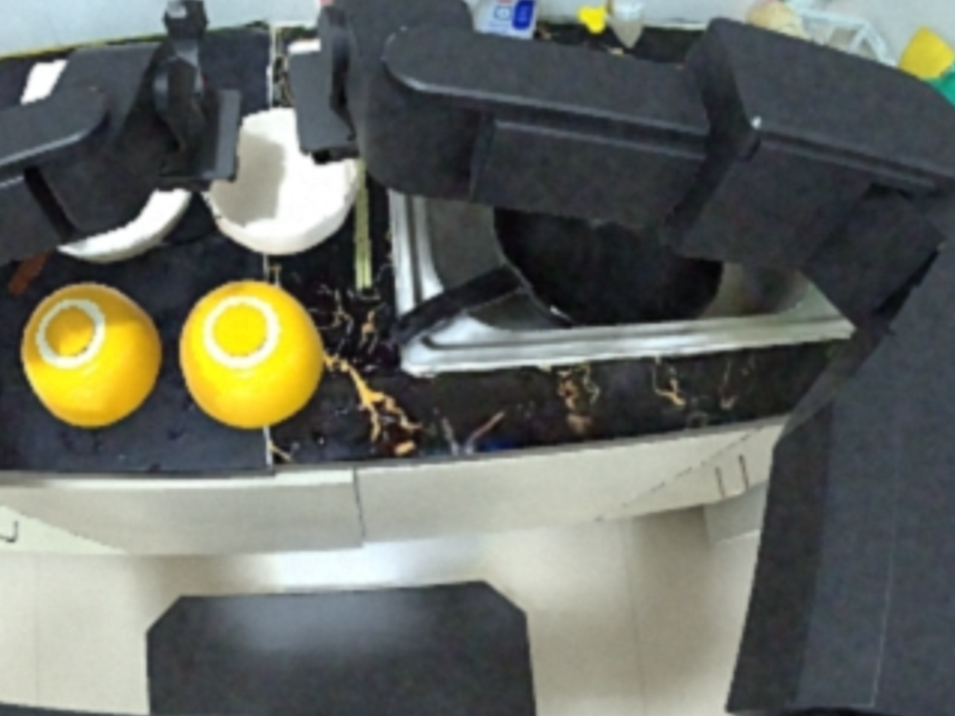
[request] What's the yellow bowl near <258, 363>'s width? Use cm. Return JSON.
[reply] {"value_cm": 13.2}
